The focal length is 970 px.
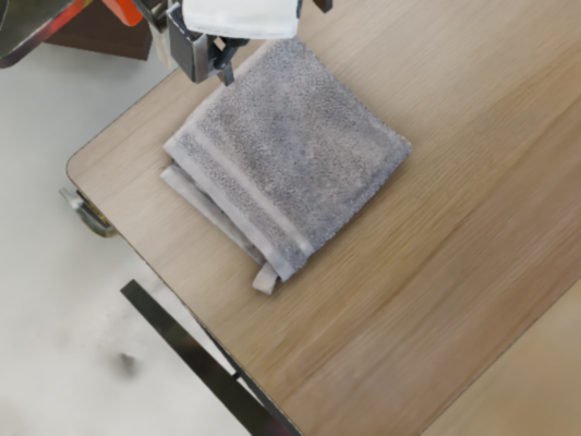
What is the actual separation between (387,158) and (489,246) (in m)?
0.123

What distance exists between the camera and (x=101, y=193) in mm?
899

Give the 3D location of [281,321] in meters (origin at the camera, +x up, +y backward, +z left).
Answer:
(-0.092, -0.865, 0.008)

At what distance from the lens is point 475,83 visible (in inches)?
36.53

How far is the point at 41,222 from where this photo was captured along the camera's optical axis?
5.348 feet

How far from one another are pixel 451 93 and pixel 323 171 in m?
0.153

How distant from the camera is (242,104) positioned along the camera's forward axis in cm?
89.0

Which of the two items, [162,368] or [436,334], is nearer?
[436,334]

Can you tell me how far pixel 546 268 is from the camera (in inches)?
34.55

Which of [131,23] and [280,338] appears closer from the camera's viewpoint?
[280,338]

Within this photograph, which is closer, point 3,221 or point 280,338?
point 280,338

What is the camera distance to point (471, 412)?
0.715 meters

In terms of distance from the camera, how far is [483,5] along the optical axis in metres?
0.951

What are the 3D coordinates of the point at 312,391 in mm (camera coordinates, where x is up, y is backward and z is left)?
(-152, -848, -19)

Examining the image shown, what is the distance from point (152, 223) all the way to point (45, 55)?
3.058 ft

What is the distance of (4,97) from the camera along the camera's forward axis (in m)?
1.695

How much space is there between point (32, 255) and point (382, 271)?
0.900 meters
